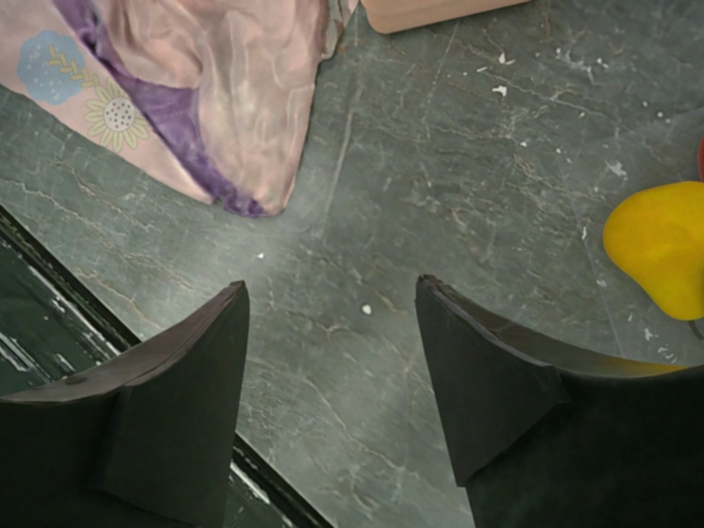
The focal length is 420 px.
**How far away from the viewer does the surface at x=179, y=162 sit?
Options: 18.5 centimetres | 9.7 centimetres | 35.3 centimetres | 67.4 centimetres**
35.3 centimetres

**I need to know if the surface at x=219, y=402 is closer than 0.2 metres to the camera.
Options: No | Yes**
Yes

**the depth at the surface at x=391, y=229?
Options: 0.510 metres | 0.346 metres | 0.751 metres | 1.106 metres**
0.346 metres

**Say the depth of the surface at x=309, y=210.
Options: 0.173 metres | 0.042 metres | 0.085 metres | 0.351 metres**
0.351 metres

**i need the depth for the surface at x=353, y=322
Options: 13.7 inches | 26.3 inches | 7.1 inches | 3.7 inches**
13.7 inches

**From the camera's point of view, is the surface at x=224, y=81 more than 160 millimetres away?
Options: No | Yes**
Yes

